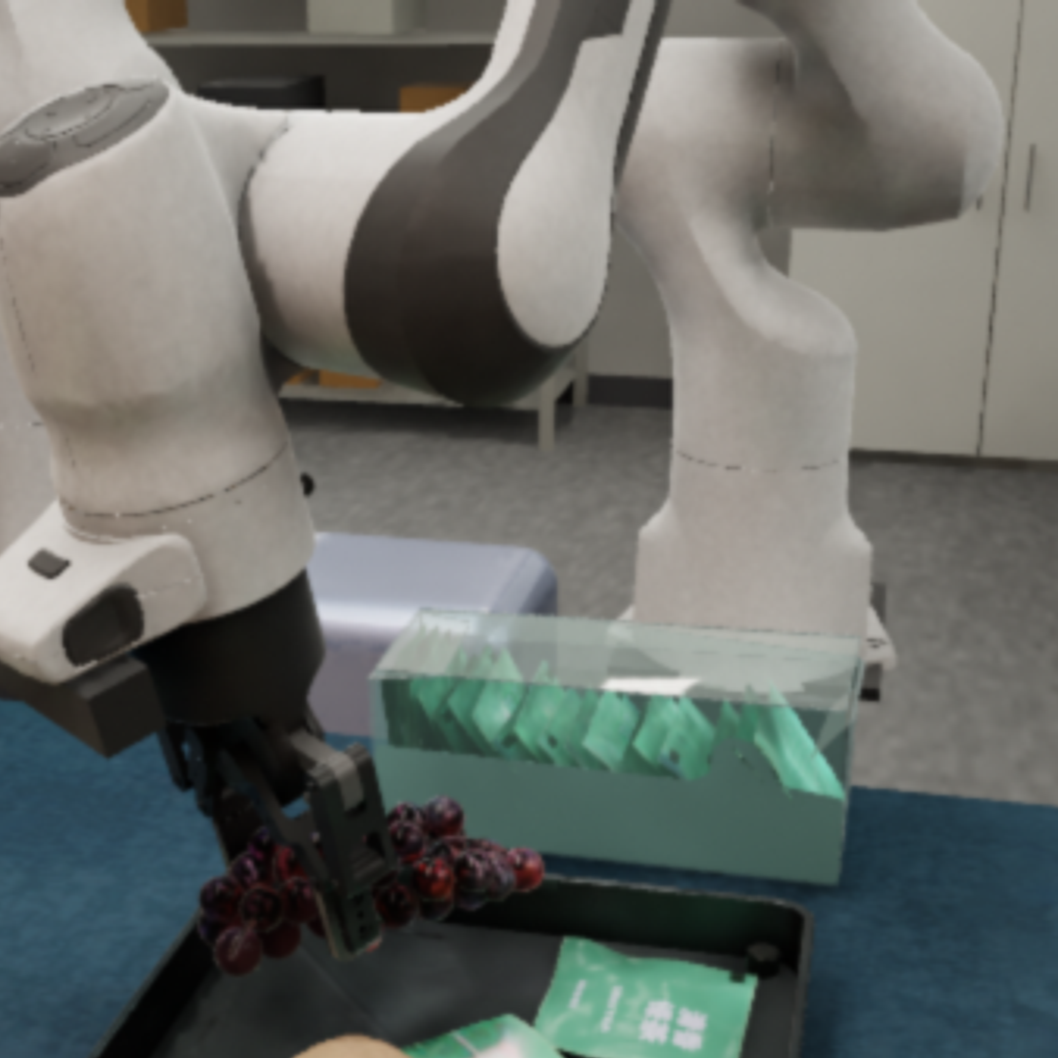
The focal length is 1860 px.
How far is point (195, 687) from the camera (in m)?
0.691
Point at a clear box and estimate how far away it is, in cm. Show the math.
Pixel: (627, 755)
Edges: (369, 708), (850, 762)
Apparent size = √((850 - 369)² + (762 - 708)²) = 484 px
True size ≈ 24.1 cm
Depth = focal length · true size / apparent size = 1860 · 24.1 / 484 = 92.6 cm
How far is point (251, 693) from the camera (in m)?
0.694
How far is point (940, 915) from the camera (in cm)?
90.2
